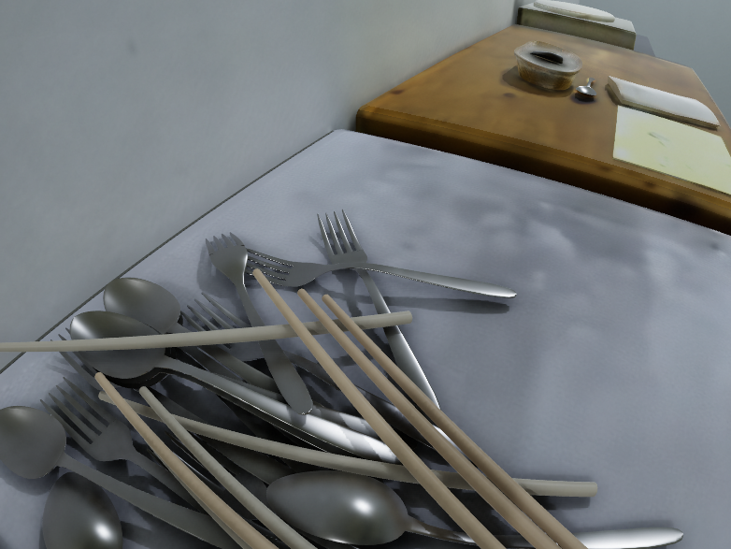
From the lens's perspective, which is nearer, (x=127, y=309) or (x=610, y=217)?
(x=127, y=309)

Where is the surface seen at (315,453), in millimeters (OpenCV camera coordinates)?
(-22, 77, 192)

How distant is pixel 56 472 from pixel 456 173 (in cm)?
38.5

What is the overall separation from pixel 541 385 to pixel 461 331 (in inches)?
2.26

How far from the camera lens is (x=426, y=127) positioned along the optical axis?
493mm

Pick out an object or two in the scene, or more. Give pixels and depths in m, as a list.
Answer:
- light chopstick (157, 339): 0.214 m
- spoon (329, 503): 0.169 m
- yellow paper sheet (648, 135): 0.486 m

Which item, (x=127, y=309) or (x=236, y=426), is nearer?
(x=236, y=426)

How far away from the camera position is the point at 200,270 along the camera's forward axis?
12.15 inches

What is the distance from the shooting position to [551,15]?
1.037 metres

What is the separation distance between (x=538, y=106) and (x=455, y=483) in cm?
50.8

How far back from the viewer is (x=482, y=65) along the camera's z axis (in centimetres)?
69.8

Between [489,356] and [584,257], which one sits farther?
[584,257]

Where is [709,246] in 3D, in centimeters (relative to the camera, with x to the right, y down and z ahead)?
(30.0, -1.8, 33.1)

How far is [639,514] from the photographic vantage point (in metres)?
0.172

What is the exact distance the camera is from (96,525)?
15.8 cm

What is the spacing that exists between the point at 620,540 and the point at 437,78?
2.009 ft

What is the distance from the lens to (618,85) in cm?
58.5

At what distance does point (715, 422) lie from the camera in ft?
0.668
